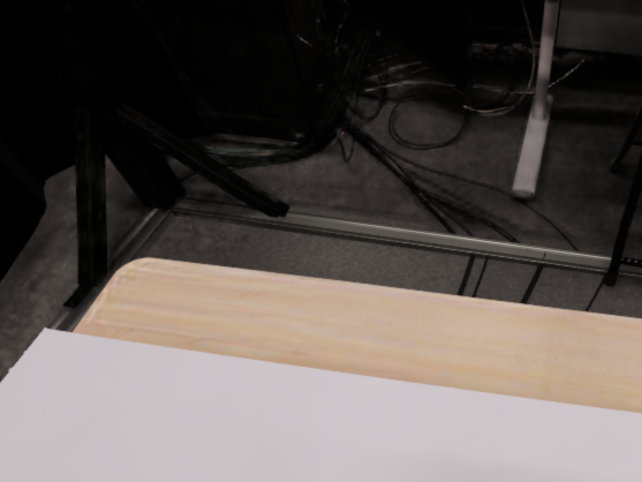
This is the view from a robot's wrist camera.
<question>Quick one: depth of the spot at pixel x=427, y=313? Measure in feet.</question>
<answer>1.4 feet</answer>
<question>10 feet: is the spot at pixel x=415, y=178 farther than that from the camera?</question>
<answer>no</answer>
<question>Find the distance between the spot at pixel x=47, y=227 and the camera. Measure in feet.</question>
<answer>5.5 feet</answer>
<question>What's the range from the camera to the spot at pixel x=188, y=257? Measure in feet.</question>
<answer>4.8 feet</answer>
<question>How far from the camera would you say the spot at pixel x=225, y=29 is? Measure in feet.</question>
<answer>4.7 feet</answer>
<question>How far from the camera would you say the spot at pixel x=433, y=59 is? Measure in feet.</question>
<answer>6.0 feet</answer>
